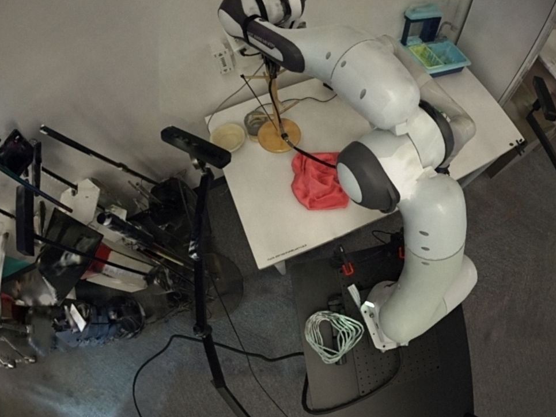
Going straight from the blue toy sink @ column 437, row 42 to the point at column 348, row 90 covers 1.43 m.
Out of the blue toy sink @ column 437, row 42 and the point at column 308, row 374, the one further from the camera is the blue toy sink @ column 437, row 42.
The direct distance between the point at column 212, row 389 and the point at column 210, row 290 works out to 0.65 m.
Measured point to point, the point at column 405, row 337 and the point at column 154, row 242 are 1.77 m apart.
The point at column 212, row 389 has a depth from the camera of 1.48 m.
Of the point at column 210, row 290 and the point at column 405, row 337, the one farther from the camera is the point at column 210, row 290.
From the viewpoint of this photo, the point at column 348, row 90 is 0.36 m away.
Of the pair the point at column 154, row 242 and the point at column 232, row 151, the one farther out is the point at column 154, row 242.
